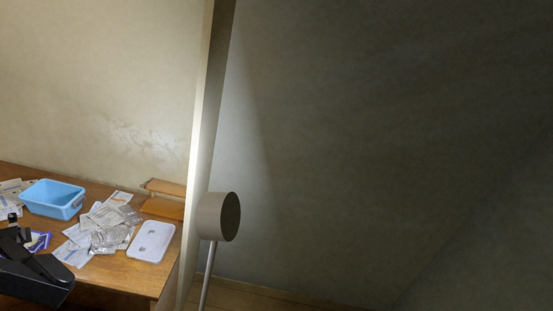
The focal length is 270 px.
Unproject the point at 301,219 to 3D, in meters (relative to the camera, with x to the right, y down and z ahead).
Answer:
(0.163, 0.416, 1.770)

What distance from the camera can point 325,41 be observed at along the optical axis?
1208 mm

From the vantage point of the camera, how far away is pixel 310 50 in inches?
48.46

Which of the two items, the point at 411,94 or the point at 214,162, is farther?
the point at 214,162

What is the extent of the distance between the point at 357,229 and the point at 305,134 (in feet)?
2.547

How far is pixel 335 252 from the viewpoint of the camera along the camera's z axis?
1.912m

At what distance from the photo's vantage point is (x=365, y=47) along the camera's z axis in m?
1.207

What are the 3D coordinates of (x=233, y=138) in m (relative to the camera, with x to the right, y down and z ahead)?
(-0.239, -0.093, 1.495)

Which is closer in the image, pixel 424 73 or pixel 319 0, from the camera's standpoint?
pixel 319 0

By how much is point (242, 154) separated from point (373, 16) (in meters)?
0.928

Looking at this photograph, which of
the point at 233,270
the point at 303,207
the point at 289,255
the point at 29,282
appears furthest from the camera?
the point at 233,270

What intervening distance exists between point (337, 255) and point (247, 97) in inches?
50.17

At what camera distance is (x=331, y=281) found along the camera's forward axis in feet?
6.825

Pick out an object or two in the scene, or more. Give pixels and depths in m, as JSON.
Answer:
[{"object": "white box lid", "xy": [150, 231], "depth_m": 1.501}, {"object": "crinkled silver packet", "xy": [121, 230], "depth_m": 1.464}, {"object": "wooden desk stand", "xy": [153, 201], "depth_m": 1.692}, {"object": "blue box", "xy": [62, 195], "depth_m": 1.518}, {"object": "shiny silver packet", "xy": [109, 248], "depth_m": 1.370}, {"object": "pale packet", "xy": [81, 236], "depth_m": 1.385}]

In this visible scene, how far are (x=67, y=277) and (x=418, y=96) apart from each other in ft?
5.380

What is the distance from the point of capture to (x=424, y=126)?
1.380 meters

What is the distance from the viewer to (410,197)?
5.306 feet

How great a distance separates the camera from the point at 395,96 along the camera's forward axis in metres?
1.312
